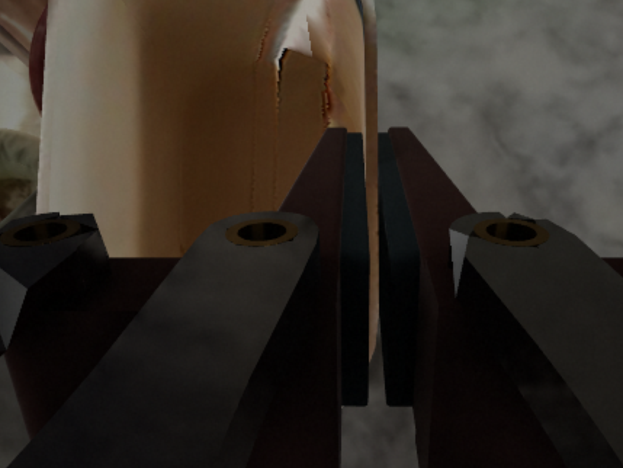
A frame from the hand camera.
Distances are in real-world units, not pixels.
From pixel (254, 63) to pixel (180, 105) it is 27 millimetres.
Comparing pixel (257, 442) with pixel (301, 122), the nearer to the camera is pixel (257, 442).
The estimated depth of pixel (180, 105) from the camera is 172 millimetres.
